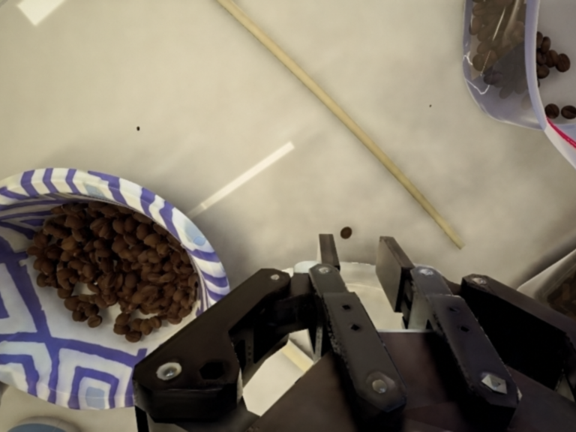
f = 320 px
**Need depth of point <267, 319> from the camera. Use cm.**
12.0 cm

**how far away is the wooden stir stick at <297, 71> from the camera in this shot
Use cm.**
18.3 cm

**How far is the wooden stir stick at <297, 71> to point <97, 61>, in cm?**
10.8 cm

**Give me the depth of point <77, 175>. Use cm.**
16.9 cm

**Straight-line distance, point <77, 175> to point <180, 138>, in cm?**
5.6 cm

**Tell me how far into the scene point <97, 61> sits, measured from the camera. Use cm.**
18.8 cm

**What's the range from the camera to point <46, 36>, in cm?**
18.5 cm

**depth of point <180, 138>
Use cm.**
20.0 cm

